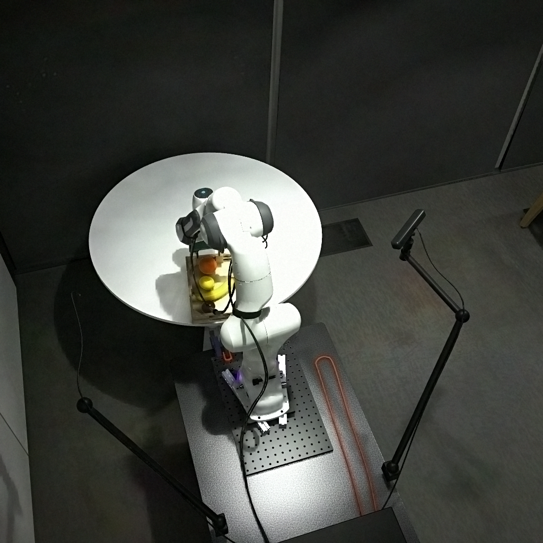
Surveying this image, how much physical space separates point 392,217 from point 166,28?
1.82 metres

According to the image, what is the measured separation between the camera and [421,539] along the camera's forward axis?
103.04 inches

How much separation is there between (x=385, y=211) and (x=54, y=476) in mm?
2378

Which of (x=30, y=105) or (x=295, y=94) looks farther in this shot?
(x=295, y=94)

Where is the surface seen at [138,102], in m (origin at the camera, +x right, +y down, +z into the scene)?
(-0.610, -0.778, 2.839)

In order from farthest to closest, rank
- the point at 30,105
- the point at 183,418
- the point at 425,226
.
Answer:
1. the point at 425,226
2. the point at 30,105
3. the point at 183,418

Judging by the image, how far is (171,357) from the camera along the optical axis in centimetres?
312.7

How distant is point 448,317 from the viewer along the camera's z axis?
335.3 centimetres

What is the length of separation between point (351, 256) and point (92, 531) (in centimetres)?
197.4

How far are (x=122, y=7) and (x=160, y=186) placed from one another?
76.4cm

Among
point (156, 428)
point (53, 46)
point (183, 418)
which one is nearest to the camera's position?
point (183, 418)

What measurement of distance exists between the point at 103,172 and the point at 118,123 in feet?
0.98

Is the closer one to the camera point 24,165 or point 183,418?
point 183,418

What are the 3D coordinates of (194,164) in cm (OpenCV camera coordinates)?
(-36.5, -51.1, 294.4)

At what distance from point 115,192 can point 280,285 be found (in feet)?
2.96

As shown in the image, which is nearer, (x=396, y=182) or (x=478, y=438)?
(x=478, y=438)

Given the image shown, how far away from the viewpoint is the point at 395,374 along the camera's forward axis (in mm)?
3116

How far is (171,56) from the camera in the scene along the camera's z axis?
2713 mm

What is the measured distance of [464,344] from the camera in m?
3.24

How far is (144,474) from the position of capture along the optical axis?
9.001ft

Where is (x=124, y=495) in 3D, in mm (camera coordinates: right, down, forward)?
(-636, 972, 2683)

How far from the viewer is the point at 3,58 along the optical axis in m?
2.50

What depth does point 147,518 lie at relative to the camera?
2.63 m
